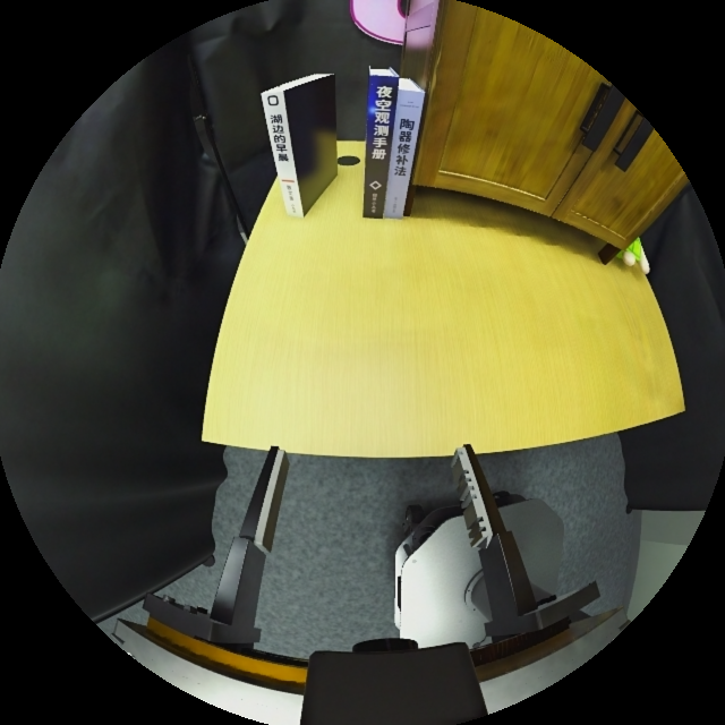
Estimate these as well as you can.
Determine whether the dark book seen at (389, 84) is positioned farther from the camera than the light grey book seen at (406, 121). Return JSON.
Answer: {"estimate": false}
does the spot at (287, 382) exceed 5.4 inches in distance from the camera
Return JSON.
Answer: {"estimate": true}
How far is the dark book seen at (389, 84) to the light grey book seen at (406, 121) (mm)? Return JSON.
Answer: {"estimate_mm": 63}
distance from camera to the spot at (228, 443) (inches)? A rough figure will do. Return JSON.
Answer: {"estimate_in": 11}
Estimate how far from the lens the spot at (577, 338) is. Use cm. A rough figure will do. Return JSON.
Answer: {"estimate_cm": 36}
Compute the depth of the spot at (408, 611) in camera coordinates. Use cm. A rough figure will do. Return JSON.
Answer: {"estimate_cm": 48}
